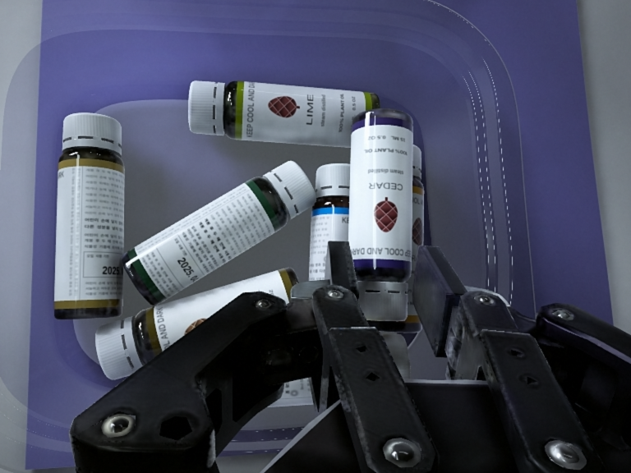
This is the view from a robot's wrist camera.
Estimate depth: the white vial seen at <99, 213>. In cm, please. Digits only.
18.3
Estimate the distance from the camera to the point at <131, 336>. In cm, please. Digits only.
18.0
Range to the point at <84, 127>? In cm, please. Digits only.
18.6
